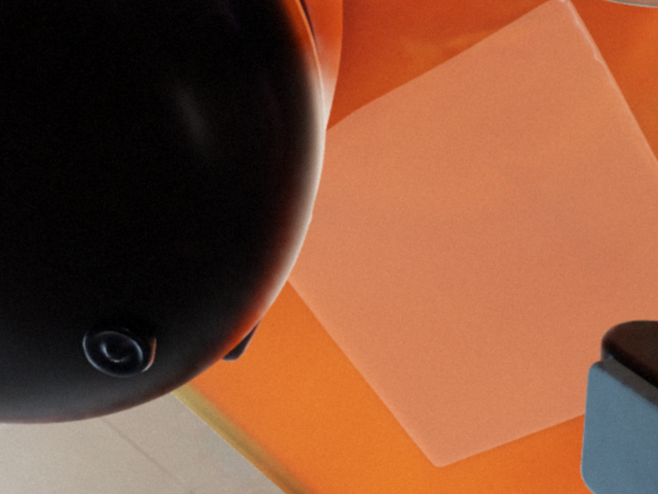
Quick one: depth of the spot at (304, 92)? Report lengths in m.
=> 0.321 m
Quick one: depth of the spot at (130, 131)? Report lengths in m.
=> 0.281 m
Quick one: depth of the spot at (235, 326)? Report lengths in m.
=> 0.350 m
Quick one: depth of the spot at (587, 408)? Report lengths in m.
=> 0.130 m
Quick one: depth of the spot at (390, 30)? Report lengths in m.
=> 0.516 m
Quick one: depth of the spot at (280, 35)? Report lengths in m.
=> 0.308 m
